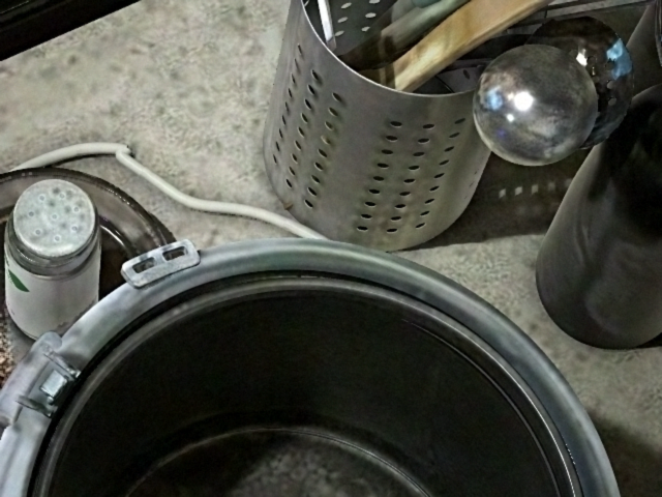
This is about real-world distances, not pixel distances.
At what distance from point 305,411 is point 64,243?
5.47 inches

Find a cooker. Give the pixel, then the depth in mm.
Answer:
(205, 267), 1017 mm

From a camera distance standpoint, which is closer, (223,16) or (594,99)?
(594,99)

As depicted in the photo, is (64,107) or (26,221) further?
(64,107)

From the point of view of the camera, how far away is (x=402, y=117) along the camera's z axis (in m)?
1.12

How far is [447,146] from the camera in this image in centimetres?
115.4

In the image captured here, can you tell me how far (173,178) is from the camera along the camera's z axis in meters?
1.27

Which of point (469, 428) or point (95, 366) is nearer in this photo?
point (95, 366)

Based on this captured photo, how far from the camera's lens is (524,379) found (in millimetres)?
1016

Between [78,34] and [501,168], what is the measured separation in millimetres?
241

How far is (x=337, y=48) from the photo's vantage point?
4.257 feet

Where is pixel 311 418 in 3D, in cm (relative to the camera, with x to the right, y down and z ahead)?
(-0.9, 8.1, 113.7)

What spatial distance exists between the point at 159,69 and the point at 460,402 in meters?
0.32

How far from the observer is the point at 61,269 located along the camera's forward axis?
113.9 centimetres

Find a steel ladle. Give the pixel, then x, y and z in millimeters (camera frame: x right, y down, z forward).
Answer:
[550, 98], at (98, -67, 1069)

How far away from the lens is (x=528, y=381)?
40.00 inches

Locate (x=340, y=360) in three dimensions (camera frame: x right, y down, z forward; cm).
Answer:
(0.4, 5.1, 107.9)

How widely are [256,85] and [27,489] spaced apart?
383 mm

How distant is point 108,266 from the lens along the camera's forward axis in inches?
48.95
